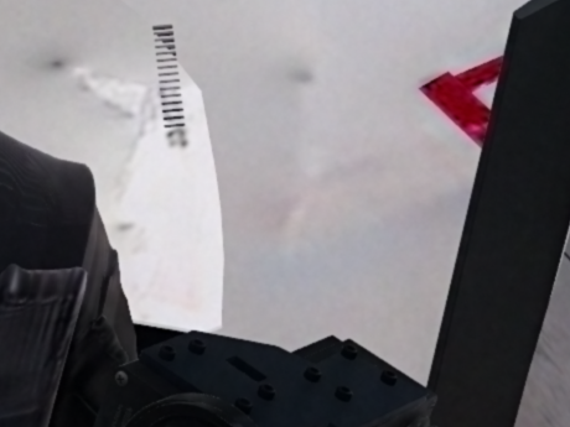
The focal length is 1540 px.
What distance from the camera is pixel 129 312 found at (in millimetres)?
860

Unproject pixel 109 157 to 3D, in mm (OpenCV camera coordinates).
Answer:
(-108, -34, 947)

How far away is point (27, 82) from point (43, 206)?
0.210m

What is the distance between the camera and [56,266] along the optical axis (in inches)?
29.12

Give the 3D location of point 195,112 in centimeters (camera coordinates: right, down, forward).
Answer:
(-5.7, -6.5, 97.8)

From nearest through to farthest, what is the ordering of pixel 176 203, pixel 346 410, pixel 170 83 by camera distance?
pixel 346 410, pixel 176 203, pixel 170 83

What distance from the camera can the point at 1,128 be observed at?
0.961 metres

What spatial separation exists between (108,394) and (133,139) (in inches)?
22.73

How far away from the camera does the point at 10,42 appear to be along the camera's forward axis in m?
1.018

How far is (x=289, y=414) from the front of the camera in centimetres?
38.8

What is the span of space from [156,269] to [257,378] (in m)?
0.487

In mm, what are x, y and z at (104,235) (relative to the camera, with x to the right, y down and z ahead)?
(-103, 13, 884)

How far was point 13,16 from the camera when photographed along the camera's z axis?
1.037 meters

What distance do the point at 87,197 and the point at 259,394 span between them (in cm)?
46.9

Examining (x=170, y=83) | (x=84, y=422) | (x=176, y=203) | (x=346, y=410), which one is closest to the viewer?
(x=346, y=410)

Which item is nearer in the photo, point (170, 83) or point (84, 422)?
point (84, 422)

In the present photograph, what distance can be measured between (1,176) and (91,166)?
145 mm

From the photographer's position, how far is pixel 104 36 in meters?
1.026

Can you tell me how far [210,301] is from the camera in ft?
2.857

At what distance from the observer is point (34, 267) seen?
727mm

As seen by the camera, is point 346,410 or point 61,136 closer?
point 346,410

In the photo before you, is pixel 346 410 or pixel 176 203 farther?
pixel 176 203

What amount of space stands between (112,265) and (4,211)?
0.114m
